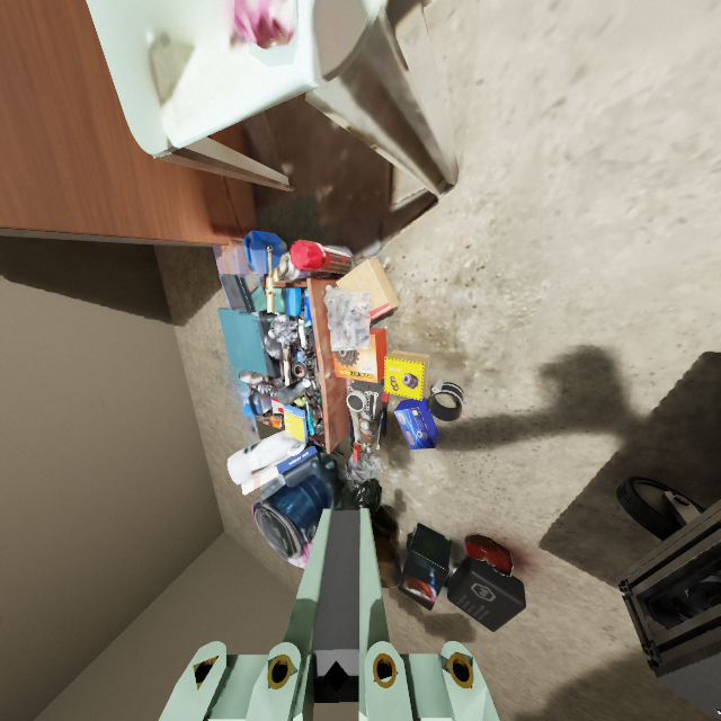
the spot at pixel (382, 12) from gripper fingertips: 40.0 cm.
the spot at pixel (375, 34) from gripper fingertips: 41.7 cm.
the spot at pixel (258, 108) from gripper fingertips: 42.7 cm.
